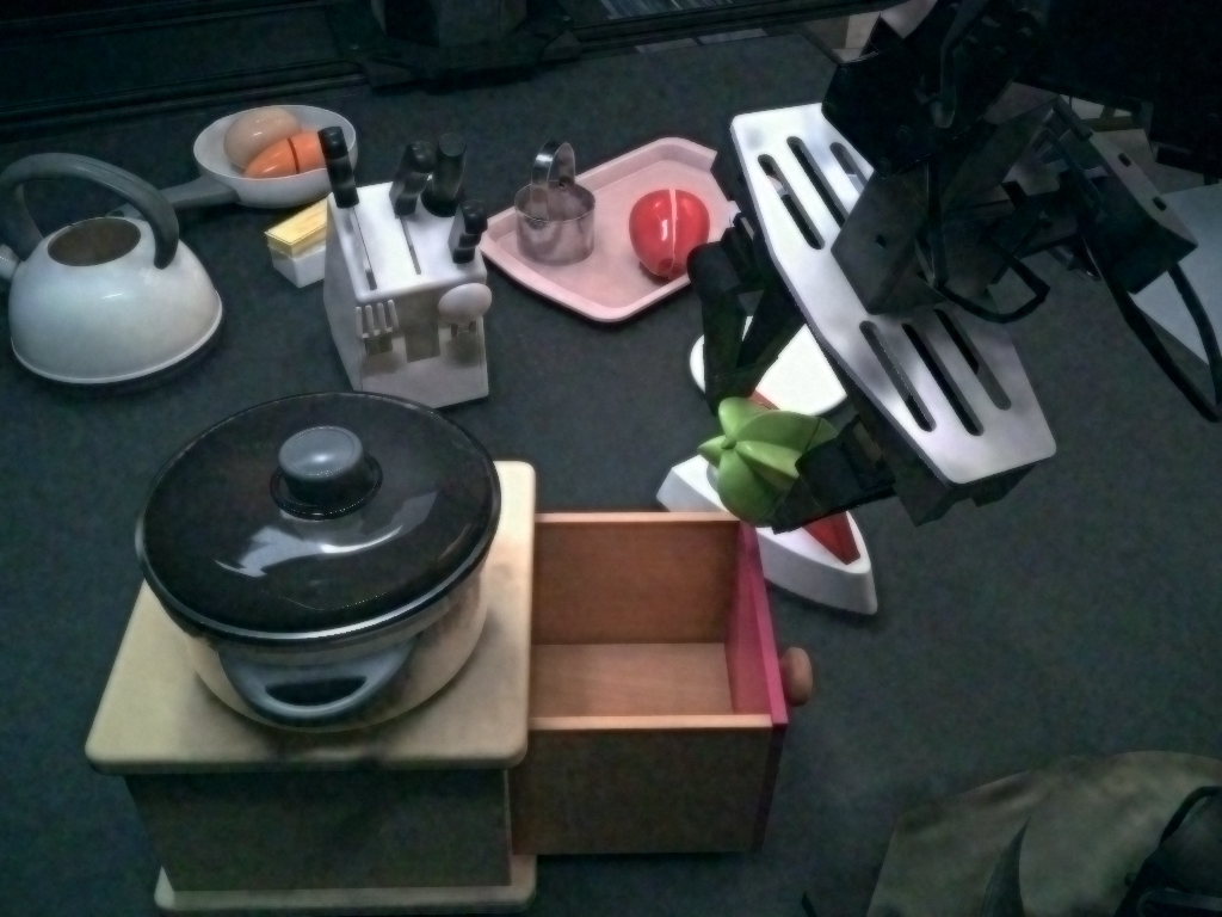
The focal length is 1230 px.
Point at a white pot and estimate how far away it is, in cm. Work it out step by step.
Location: (329, 690)
Edge pixels: (199, 674), (482, 628)
Size in pixels = √((482 − 199)² + (674 − 628)²) = 287 px
Physical size ≈ 9.5 cm
Depth = focal length × physical size ÷ size in pixels = 1230 × 9.5 ÷ 287 = 40.7 cm
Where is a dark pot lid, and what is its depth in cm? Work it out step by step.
Location: (406, 477)
Edge pixels: (136, 555), (499, 482)
Size in pixels = √((499 − 136)² + (555 − 482)²) = 370 px
Physical size ≈ 12.0 cm
Depth = focal length × physical size ÷ size in pixels = 1230 × 12.0 ÷ 370 = 39.9 cm
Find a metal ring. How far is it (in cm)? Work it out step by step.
Location: (555, 233)
Edge pixels: (554, 140), (554, 266)
Size in pixels = 266 − 140 = 126 px
Physical size ≈ 8.2 cm
Depth = focal length × physical size ÷ size in pixels = 1230 × 8.2 ÷ 126 = 80.0 cm
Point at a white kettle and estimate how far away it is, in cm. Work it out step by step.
Location: (160, 300)
Edge pixels: (90, 157), (130, 394)
Size in pixels = √((130 − 90)² + (394 − 157)²) = 240 px
Physical size ≈ 13.6 cm
Depth = focal length × physical size ÷ size in pixels = 1230 × 13.6 ÷ 240 = 69.7 cm
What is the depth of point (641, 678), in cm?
56.0
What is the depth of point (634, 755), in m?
0.453
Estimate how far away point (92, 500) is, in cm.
66.4
